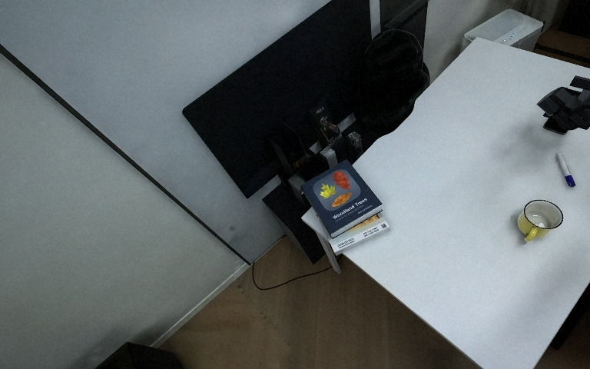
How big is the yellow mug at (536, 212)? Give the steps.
Real span ~ 10.6 cm
Opposite edges: (531, 201), (547, 234)
Span in pixels = sqrt((547 - 531)**2 + (234 - 201)**2) = 37 px
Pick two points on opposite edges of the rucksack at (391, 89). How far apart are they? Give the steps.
Real span ~ 46.0 cm
Opposite edges: (384, 129), (402, 30)
Span in pixels = sqrt((402 - 384)**2 + (129 - 30)**2) = 101 px
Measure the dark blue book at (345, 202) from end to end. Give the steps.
Real span ~ 24.0 cm
Opposite edges: (326, 170), (358, 224)
Span in pixels = sqrt((358 - 326)**2 + (224 - 170)**2) = 63 px
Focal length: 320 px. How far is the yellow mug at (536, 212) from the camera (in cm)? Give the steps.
Depth = focal length * real span / span in pixels = 320 * 10.6 / 37 = 91.7 cm
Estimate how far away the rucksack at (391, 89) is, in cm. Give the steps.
Depth = focal length * real span / span in pixels = 320 * 46.0 / 101 = 145.7 cm
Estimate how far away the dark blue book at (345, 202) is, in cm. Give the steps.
Depth = focal length * real span / span in pixels = 320 * 24.0 / 63 = 121.9 cm
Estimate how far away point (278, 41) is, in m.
1.142
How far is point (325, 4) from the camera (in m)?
1.181
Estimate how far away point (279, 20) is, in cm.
110.0
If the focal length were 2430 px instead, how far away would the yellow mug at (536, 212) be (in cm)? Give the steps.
Depth = focal length * real span / span in pixels = 2430 * 10.6 / 37 = 696.2 cm
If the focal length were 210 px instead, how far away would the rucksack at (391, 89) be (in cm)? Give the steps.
Depth = focal length * real span / span in pixels = 210 * 46.0 / 101 = 95.6 cm
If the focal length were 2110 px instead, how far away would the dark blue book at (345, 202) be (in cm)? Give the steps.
Depth = focal length * real span / span in pixels = 2110 * 24.0 / 63 = 803.8 cm
